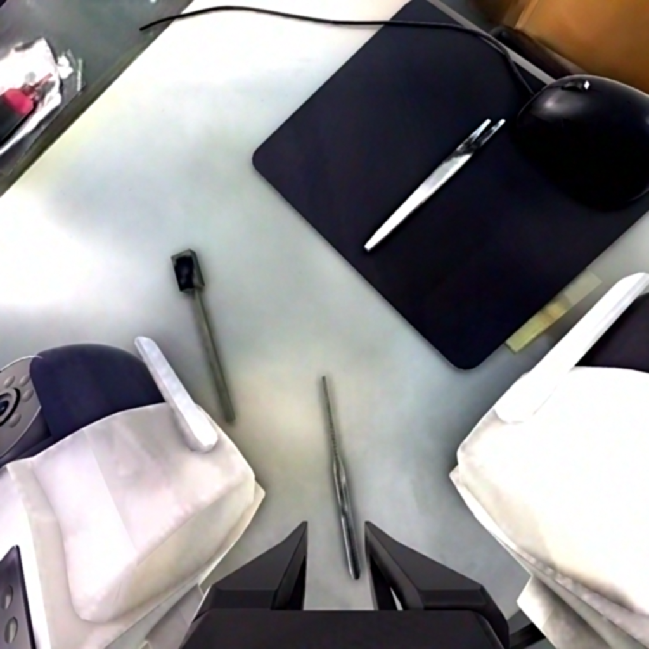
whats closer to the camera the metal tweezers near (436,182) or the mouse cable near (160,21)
The metal tweezers is in front.
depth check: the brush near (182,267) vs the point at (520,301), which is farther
The farther one is the brush near (182,267).
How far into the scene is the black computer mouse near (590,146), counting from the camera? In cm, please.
Somewhere near 18.1 centimetres.
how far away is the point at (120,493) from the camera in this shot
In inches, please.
Approximately 4.7 inches.
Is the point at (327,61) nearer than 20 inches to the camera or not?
Yes.
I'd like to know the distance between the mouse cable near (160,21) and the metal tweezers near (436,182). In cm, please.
Close to 36.1 centimetres.
